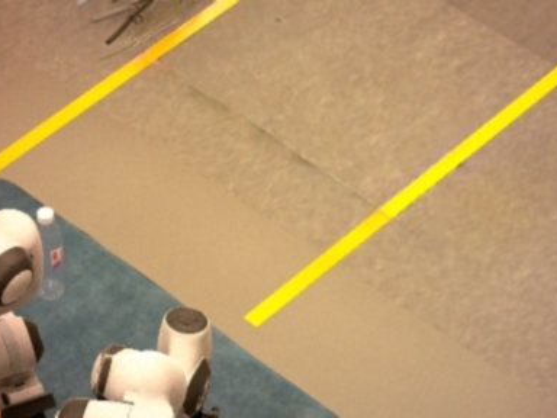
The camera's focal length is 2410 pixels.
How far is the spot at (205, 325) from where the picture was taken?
about 3.89 m
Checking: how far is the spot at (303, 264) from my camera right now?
about 5.65 m
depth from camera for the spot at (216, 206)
about 5.76 m
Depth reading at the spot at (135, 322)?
about 4.54 m
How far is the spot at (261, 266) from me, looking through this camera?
about 5.64 m
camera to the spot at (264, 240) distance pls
about 5.69 m
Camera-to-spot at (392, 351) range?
about 5.48 m
